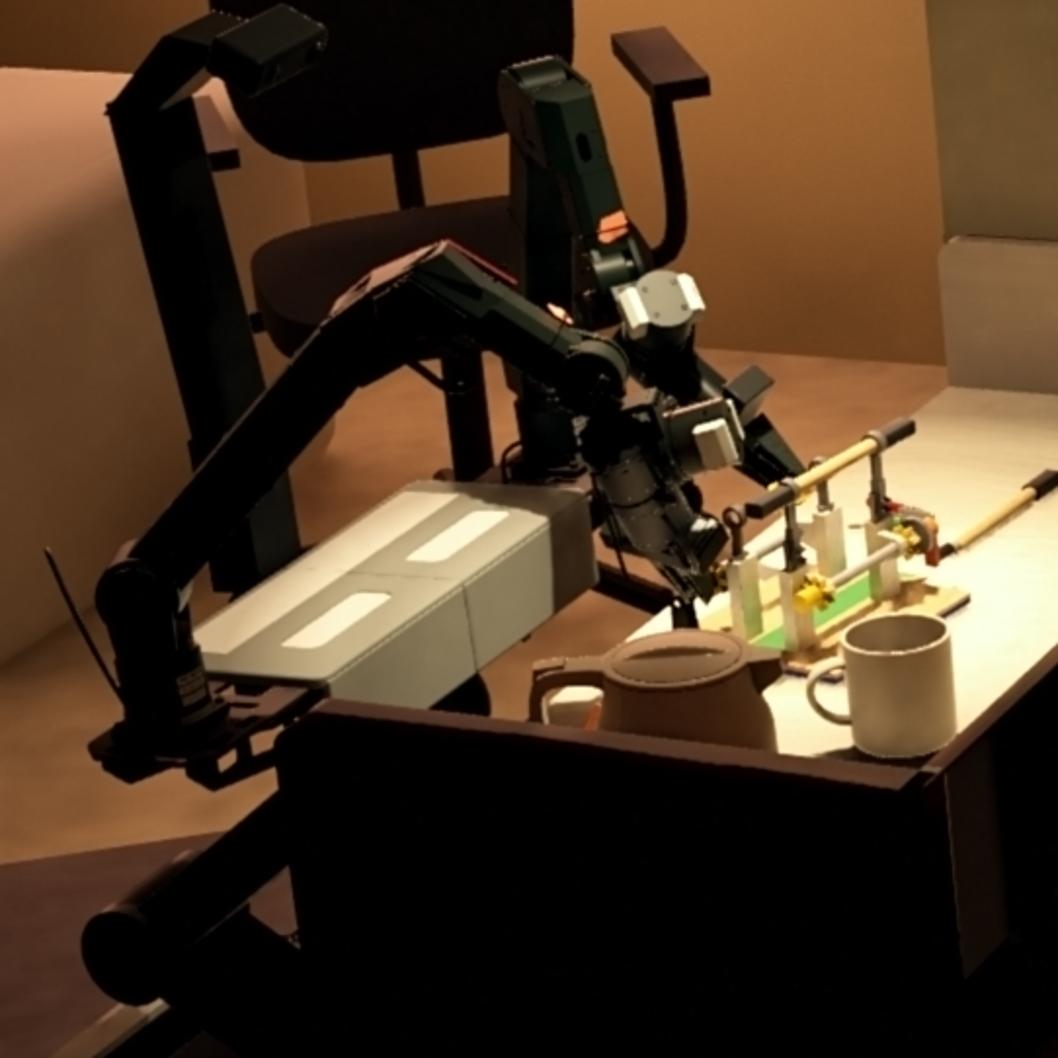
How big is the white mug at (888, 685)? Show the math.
Real size ≈ 11.9 cm
Edges: (806, 691), (954, 681)
Size in the image = sqrt((954 - 806)^2 + (691 - 681)^2) = 148 px
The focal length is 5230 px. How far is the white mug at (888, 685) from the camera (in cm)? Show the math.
Distance = focal length * real size / size in the image = 5230 * 11.9 / 148 = 420.5 cm
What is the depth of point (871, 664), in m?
4.172
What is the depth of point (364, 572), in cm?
469.1
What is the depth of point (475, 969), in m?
3.989
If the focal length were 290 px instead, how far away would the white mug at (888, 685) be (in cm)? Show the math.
Distance = focal length * real size / size in the image = 290 * 11.9 / 148 = 23.3 cm
